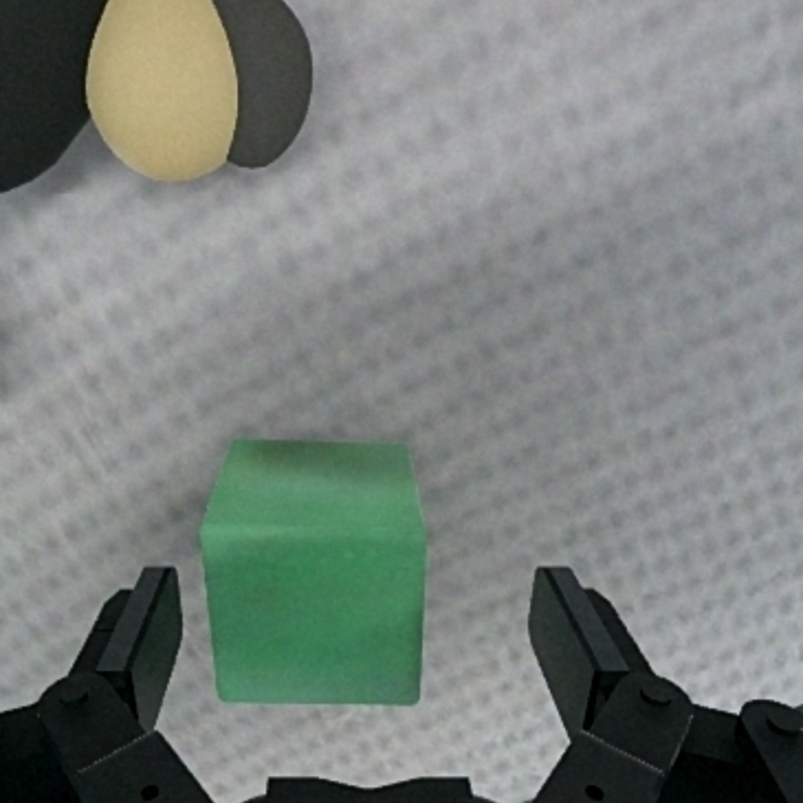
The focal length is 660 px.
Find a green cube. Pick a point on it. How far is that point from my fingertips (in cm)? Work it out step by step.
Where the fingertips would meet: pixel (355, 585), depth ≈ 16.6 cm
Green cube: pixel (337, 557), depth ≈ 15.6 cm
Forward = object depth − fingertip depth = 15.6 − 16.6 = -1.0 cm
Right of the fingertips ≈ -0.4 cm
Down from the fingertips ≈ -0.8 cm
Total distance = √(forward² + right² + down²) = √((-1.0)² + (-0.4)² + (-0.8)²) = 1.3 cm
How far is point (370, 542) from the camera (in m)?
0.155
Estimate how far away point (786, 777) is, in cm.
10.0
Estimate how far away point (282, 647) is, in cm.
16.6
